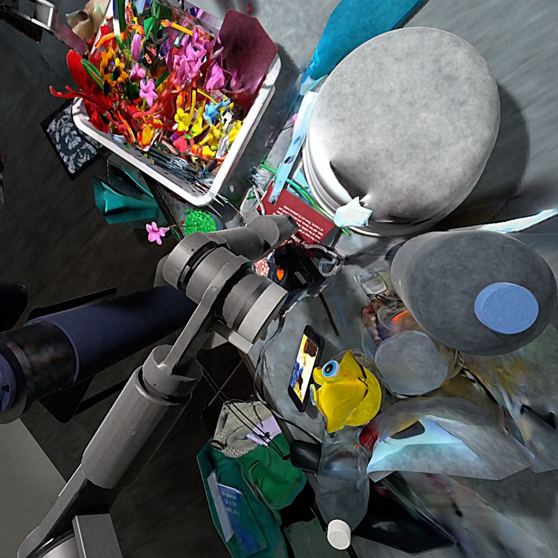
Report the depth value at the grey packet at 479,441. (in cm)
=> 47.2 centimeters
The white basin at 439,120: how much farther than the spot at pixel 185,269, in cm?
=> 18.0 centimeters
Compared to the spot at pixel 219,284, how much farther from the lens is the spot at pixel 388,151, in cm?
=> 21.1 centimeters
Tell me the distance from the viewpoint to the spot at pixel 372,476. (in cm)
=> 49.4 centimeters
